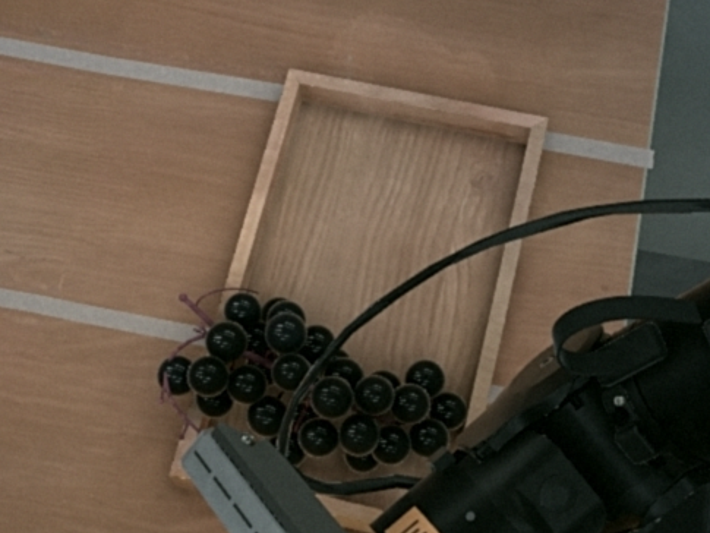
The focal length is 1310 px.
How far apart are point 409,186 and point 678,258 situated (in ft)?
2.81

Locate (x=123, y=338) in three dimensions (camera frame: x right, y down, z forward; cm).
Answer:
(-13.6, 4.3, 76.3)

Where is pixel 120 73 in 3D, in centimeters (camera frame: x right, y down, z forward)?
(-14.9, -12.3, 83.3)

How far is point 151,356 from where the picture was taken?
2.488 feet

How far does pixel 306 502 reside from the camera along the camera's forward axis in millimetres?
443

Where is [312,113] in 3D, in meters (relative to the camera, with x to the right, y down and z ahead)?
(-0.026, -0.094, 0.813)

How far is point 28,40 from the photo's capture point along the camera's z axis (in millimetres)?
845

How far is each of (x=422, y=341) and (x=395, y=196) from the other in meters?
0.09

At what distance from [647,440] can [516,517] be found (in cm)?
5.2

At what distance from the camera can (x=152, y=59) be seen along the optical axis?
2.747 ft

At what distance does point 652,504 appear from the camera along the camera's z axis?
1.516ft

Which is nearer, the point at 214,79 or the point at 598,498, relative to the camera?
the point at 598,498

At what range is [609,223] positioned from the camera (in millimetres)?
786

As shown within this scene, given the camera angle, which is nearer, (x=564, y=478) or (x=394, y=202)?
(x=564, y=478)

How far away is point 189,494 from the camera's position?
0.73m

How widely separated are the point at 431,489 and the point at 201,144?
39.7 centimetres

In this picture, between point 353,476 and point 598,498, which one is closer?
point 598,498

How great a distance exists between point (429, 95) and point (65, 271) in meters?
0.24

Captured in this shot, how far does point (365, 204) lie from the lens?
78.8cm

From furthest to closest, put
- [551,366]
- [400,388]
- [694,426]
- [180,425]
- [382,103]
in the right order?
[382,103], [180,425], [400,388], [551,366], [694,426]

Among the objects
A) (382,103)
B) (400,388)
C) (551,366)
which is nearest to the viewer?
(551,366)

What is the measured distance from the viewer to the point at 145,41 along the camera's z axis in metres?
0.84

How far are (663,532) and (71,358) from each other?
1.754 ft
